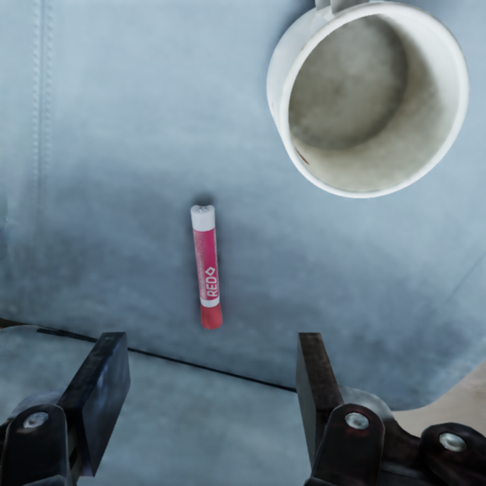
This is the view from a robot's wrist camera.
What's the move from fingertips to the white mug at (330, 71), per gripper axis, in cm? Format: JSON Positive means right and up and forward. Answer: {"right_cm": 6.9, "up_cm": 10.2, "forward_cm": 17.5}
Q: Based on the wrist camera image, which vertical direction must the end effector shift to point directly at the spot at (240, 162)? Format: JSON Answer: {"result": "up"}
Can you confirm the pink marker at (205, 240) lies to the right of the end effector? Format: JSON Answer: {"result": false}
